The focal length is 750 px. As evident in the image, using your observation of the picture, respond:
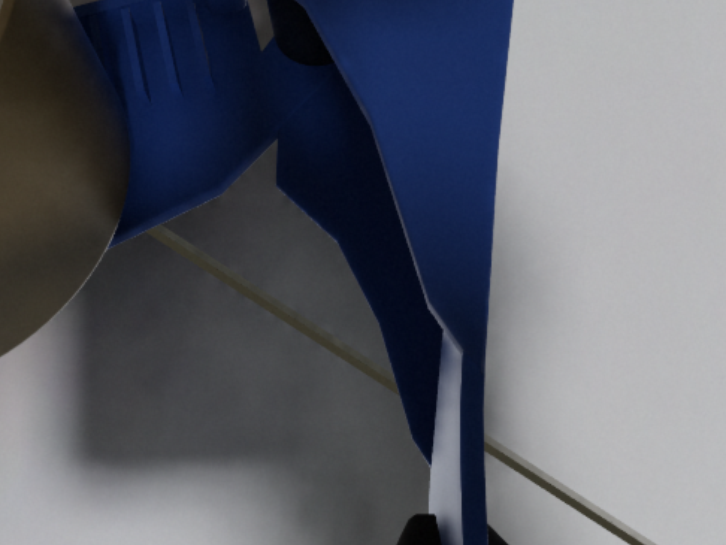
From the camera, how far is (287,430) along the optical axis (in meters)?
0.178

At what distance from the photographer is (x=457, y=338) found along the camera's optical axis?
0.228 ft

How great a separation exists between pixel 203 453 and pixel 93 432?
0.086 ft

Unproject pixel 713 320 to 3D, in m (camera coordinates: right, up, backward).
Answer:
(0.095, -0.013, -0.198)

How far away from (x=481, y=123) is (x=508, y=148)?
0.444 feet

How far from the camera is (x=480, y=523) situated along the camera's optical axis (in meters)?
0.062

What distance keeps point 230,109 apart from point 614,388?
116 millimetres

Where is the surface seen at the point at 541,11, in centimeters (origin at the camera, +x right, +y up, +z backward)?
(5.3, 7.6, -22.8)

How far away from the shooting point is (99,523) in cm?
16.8

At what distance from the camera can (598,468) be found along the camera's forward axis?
0.595ft

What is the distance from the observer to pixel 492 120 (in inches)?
3.14

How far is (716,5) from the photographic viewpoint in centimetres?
23.5

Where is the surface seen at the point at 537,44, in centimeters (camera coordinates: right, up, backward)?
(5.1, 6.5, -22.4)

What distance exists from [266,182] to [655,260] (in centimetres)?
10.7

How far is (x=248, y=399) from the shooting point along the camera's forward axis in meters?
0.180

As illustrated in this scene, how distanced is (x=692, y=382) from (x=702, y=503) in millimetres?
31

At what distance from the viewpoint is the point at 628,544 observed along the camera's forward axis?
17.5 cm
